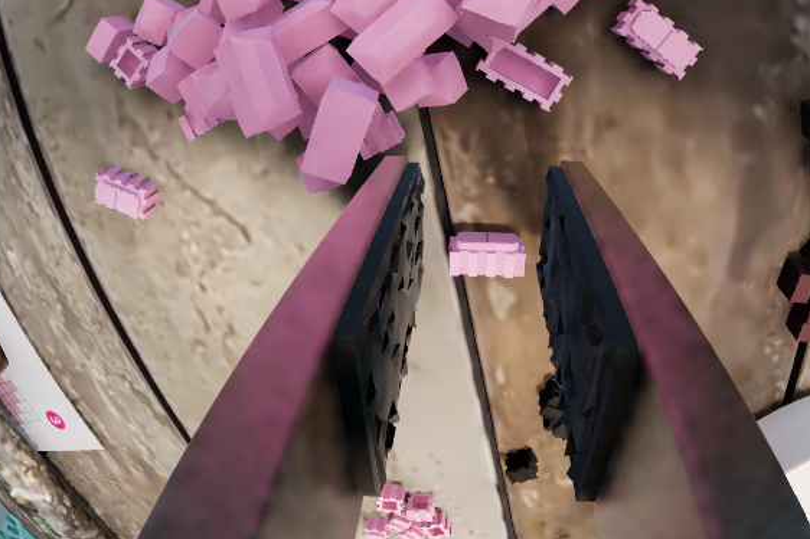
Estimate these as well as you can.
the long pink block located at (x=668, y=42) left/right of gripper - right
lateral correction for the surface at (x=698, y=170) - right
